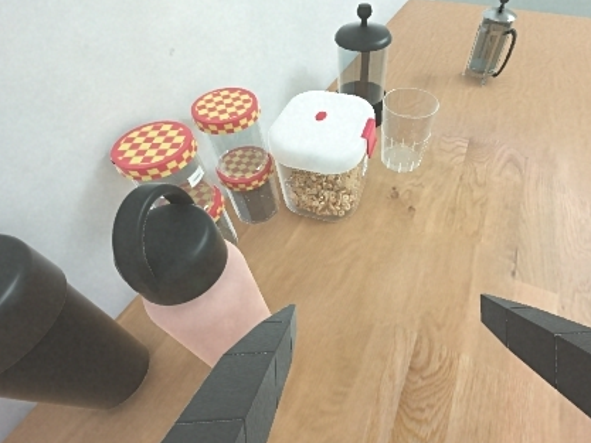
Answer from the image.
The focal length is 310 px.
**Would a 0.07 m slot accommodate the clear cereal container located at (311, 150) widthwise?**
no

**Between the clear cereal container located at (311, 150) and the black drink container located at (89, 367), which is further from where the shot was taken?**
clear cereal container

